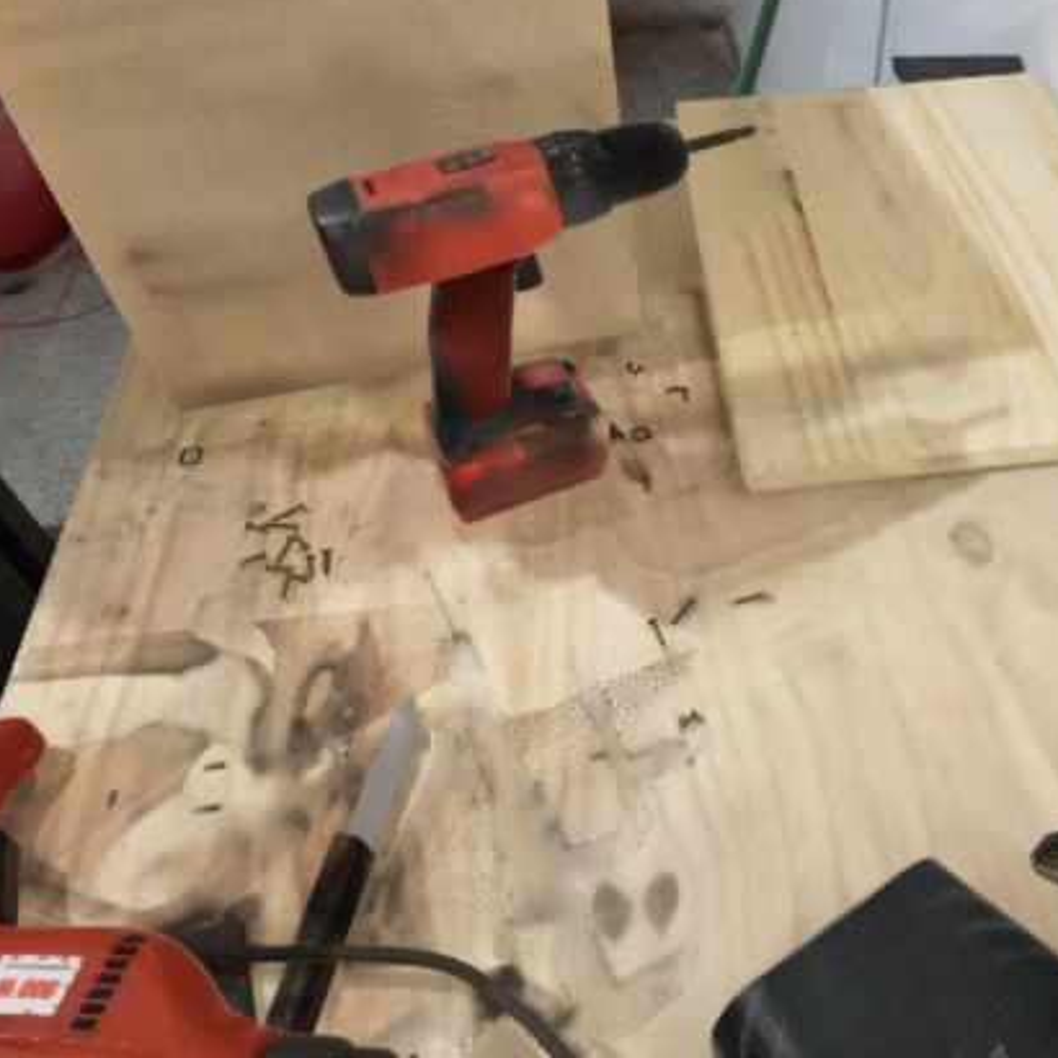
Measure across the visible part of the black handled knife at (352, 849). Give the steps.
Actual size ≈ 13.2 cm
Edge pixels: (318, 944), (406, 702)
Size in pixels = √((406 − 318)² + (944 − 702)²) = 258 px
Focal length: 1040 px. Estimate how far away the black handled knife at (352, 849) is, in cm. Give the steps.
Distance from the camera = focal length × actual size ÷ size in pixels = 1040 × 13.2 ÷ 258 = 53.2 cm
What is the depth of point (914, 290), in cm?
78.2
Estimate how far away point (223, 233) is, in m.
0.656
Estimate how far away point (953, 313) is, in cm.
76.3
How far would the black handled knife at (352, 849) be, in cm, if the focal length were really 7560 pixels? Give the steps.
Distance from the camera = focal length × actual size ÷ size in pixels = 7560 × 13.2 ÷ 258 = 386.8 cm
